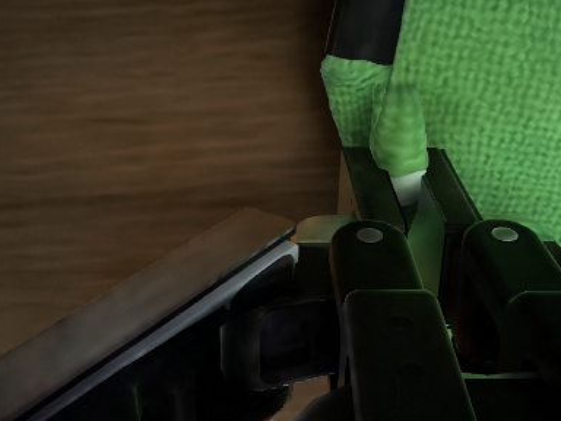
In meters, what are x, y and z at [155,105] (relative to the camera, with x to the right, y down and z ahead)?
(-0.027, -0.023, 0.173)

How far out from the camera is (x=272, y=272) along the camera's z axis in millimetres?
114

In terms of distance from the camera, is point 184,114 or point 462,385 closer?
point 462,385

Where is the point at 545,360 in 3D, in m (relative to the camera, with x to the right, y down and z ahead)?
(0.031, 0.018, 0.096)

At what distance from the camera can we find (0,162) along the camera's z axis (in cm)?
17.6

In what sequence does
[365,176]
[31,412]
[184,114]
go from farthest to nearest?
1. [184,114]
2. [365,176]
3. [31,412]

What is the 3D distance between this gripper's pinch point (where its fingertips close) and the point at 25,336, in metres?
0.096

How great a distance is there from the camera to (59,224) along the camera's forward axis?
0.600 feet

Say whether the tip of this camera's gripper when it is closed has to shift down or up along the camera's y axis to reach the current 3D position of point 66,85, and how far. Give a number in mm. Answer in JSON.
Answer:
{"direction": "up", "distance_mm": 22}

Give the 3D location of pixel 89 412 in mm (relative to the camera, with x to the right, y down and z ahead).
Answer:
(-21, 22, 87)

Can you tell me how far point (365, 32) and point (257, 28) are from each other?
2.4 centimetres

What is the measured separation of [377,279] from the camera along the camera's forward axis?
11.4 centimetres

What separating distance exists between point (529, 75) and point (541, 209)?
0.032m

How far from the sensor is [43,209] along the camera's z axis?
0.181 metres

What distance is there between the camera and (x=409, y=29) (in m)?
0.158

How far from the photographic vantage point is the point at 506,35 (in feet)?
0.512

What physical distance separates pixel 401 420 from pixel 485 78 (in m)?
0.094

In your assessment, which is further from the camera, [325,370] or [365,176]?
[365,176]

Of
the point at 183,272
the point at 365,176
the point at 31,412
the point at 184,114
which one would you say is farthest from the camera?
the point at 184,114

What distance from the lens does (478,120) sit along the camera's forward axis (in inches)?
6.36

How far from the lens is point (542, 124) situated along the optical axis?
162 millimetres

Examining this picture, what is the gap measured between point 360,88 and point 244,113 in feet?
0.089

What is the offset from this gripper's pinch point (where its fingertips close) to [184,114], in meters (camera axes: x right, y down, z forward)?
(-0.044, -0.016, 0.003)

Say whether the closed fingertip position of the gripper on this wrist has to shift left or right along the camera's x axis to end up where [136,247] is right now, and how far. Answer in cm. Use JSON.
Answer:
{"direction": "left", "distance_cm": 5.7}

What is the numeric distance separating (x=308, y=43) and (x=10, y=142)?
0.224 ft

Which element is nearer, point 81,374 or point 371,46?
point 81,374
